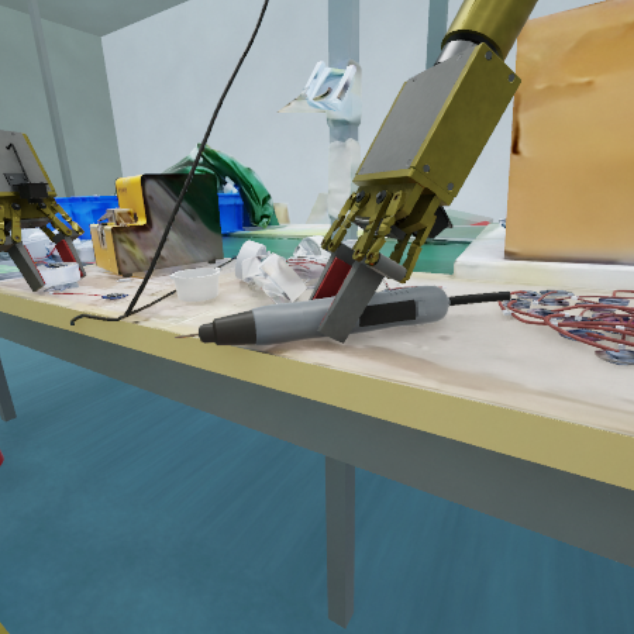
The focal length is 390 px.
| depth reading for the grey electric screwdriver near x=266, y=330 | 28.6 centimetres |
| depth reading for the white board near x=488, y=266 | 49.7 centimetres |
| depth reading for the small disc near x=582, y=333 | 30.9 centimetres |
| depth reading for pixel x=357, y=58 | 51.9 centimetres |
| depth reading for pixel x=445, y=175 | 26.6 centimetres |
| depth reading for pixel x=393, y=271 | 26.8 centimetres |
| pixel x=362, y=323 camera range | 30.8 centimetres |
